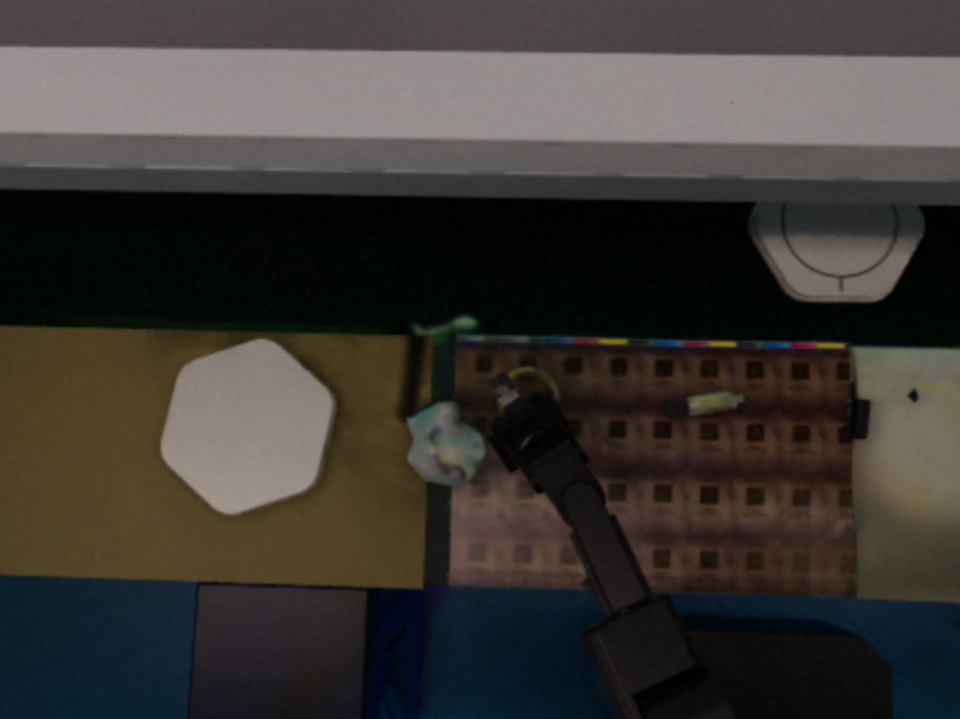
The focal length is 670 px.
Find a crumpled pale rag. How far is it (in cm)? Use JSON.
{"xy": [437, 428], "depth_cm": 95.0}
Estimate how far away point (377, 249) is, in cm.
104.5
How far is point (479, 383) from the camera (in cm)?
100.6
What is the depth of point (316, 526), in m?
0.990
